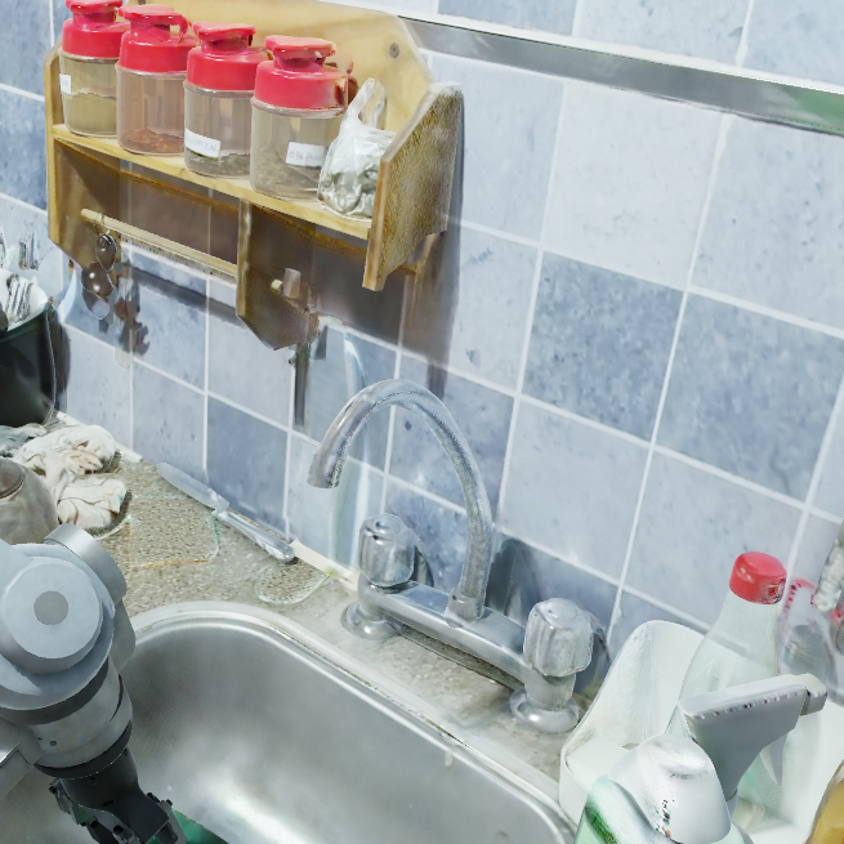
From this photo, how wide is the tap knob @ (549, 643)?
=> Around 4.9 cm.
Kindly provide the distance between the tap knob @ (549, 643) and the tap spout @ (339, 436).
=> Around 25.5 cm.
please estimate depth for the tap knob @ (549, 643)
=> Around 83.5 cm.
